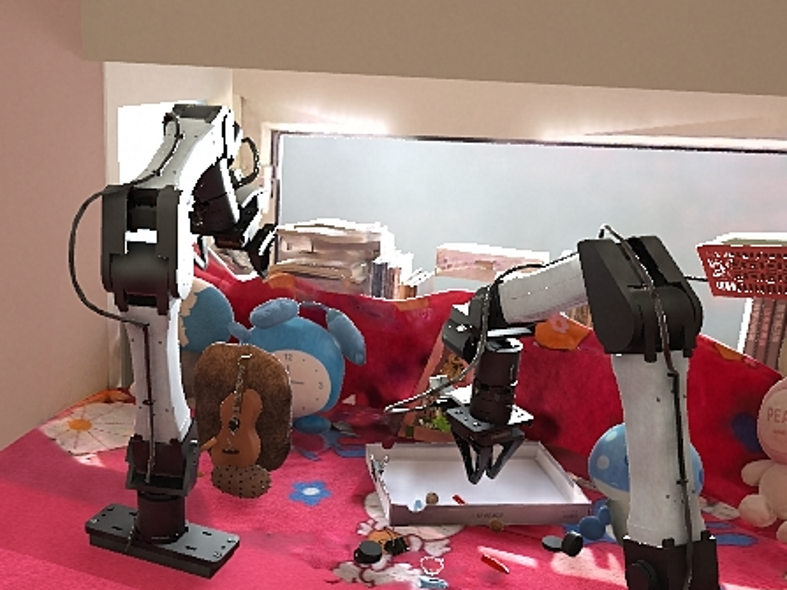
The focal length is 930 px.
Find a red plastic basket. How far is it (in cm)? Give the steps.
Position in the image: (754, 272)
Edge pixels: (783, 299), (784, 246)
Span in pixels = sqrt((784 - 783)^2 + (299 - 246)^2) = 53 px
True span ≈ 8.1 cm
Depth = focal length * true span / span in pixels = 930 * 8.1 / 53 = 142.1 cm
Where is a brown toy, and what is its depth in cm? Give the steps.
Position in the image: (238, 390)
Edge pixels: (242, 345), (242, 498)
Span in pixels = 498 - 345 = 153 px
True span ≈ 22.3 cm
Depth = focal length * true span / span in pixels = 930 * 22.3 / 153 = 135.5 cm
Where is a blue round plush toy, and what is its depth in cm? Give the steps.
Position in the image: (314, 379)
Edge pixels: (273, 299), (338, 397)
Span in pixels = sqrt((338 - 273)^2 + (397 - 299)^2) = 118 px
True span ≈ 20.1 cm
Depth = focal length * true span / span in pixels = 930 * 20.1 / 118 = 158.4 cm
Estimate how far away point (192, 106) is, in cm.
121.5
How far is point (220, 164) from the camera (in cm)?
125.7
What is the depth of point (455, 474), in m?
1.454
